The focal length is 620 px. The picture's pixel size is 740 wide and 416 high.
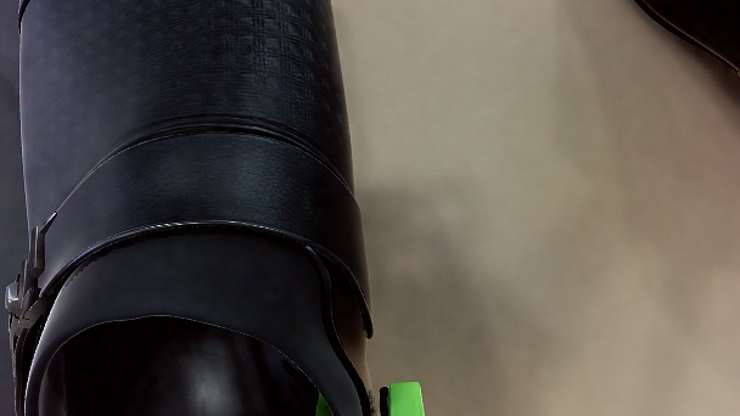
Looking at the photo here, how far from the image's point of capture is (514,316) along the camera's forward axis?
341 millimetres

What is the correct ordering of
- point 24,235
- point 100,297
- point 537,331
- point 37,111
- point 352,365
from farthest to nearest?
point 537,331, point 24,235, point 37,111, point 352,365, point 100,297

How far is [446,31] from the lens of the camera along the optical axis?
14.06 inches

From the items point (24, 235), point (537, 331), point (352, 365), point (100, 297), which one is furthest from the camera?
point (537, 331)

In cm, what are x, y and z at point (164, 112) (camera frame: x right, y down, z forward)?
(-4.1, -1.9, 12.5)

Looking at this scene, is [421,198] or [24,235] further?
[421,198]

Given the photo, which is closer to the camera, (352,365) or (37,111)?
(352,365)

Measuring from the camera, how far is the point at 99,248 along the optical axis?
0.106 meters

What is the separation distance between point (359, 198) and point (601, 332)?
15.2 cm

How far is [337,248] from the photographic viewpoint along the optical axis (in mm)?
121

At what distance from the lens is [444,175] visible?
34.8cm

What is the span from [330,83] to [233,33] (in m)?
0.024

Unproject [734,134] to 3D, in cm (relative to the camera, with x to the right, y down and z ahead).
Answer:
(20.7, -4.2, 35.5)

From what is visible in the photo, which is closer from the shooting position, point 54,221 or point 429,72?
point 54,221

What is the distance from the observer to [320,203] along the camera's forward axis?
12.2 cm

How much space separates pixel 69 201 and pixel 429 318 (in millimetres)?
242

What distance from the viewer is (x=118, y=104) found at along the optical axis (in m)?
0.135

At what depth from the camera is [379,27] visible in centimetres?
35.6

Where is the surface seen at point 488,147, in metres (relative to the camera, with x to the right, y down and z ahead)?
(0.067, -0.034, 0.351)

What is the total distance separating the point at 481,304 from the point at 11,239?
229mm

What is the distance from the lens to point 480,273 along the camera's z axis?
1.126 feet

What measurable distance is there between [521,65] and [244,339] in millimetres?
248

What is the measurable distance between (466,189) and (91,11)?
0.232m
